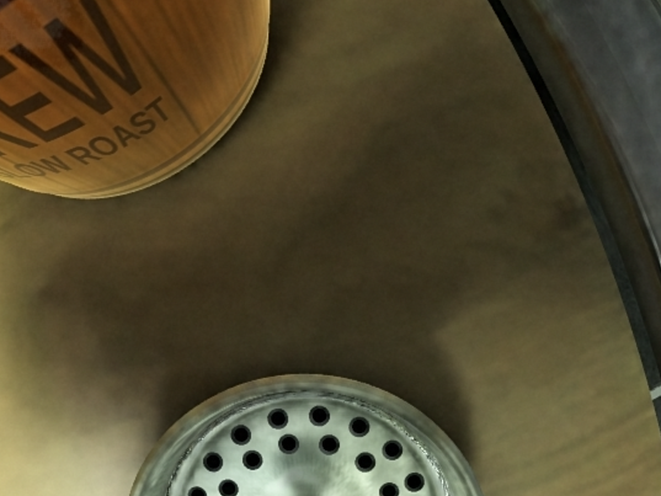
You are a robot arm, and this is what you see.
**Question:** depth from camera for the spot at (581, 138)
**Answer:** About 0.163m

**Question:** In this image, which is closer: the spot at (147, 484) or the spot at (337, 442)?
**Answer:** The spot at (147, 484)

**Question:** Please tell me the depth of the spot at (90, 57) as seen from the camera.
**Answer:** About 0.073m

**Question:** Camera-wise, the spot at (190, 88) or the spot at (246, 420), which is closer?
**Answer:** The spot at (190, 88)

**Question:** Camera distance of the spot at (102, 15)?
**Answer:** About 0.067m

